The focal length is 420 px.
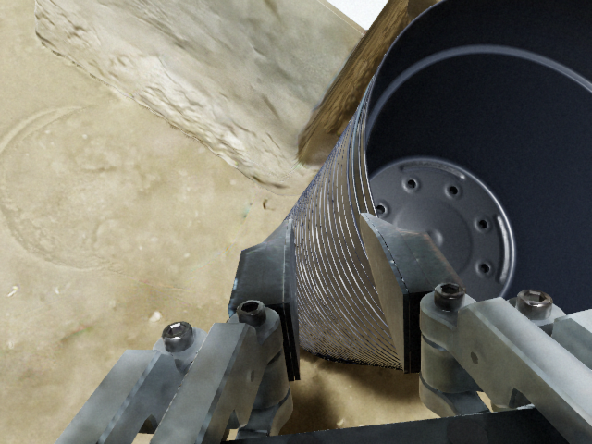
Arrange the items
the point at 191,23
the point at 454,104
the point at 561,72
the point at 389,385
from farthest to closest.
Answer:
1. the point at 389,385
2. the point at 191,23
3. the point at 454,104
4. the point at 561,72

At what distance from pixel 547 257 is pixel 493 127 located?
4.39 inches

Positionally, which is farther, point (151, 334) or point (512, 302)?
point (151, 334)

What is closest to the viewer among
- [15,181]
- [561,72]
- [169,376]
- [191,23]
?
[169,376]

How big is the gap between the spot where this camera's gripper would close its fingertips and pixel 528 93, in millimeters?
237

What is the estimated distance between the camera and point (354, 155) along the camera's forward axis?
212mm

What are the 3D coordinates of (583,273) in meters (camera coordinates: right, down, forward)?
(0.204, 0.036, 0.297)

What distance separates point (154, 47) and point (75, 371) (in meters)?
0.460

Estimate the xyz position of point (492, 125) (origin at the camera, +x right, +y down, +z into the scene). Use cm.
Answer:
(15.5, -7.6, 32.8)

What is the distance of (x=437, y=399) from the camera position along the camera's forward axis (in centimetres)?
7.8

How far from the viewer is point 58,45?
650 mm

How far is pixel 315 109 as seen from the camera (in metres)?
0.511

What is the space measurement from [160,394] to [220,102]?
577 mm

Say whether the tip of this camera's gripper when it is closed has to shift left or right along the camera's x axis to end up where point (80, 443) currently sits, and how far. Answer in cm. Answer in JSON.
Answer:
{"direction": "left", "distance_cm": 3.5}

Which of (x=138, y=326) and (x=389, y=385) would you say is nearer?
(x=138, y=326)

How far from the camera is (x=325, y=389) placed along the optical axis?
26.42 inches

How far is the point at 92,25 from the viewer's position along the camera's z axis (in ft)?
1.917

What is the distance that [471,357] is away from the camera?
65 millimetres

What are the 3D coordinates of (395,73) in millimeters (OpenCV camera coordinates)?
(58, -87, 245)

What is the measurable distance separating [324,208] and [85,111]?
0.554 metres

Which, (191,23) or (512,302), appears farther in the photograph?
(191,23)

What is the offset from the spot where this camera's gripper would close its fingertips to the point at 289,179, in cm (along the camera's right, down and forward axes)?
(-2.2, -7.2, 56.1)

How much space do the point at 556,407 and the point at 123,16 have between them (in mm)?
625

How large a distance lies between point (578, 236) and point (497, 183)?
79 mm

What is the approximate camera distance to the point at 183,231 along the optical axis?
2.182ft

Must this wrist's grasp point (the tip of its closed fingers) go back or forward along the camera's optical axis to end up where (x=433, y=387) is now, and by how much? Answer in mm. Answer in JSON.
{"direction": "back", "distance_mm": 63}

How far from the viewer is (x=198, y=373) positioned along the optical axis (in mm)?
56
